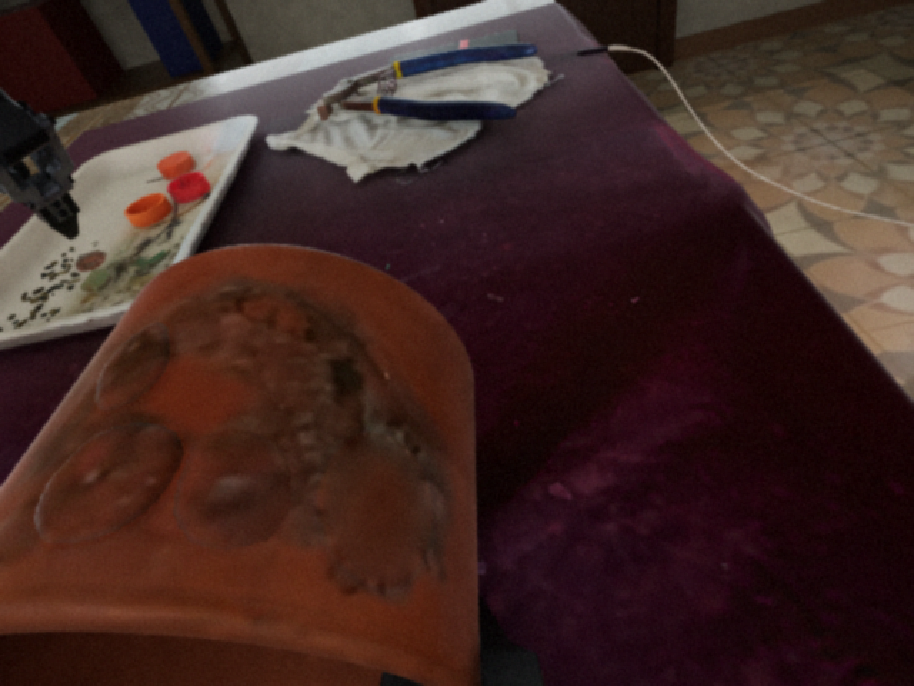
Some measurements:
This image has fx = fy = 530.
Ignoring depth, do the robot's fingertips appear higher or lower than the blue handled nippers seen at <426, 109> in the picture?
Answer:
lower
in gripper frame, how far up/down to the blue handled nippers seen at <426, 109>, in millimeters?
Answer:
225 mm up
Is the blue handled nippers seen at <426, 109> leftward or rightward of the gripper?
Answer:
left
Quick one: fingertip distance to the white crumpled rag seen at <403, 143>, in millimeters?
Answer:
approximately 363 mm
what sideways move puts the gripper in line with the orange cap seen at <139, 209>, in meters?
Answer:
0.269 m left
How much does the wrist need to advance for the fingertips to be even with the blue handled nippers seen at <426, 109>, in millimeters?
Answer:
approximately 299 mm
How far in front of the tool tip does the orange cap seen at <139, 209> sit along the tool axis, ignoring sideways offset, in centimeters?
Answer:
approximately 31.5 cm
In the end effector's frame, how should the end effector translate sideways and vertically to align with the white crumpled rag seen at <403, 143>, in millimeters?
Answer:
44 mm left, 199 mm up
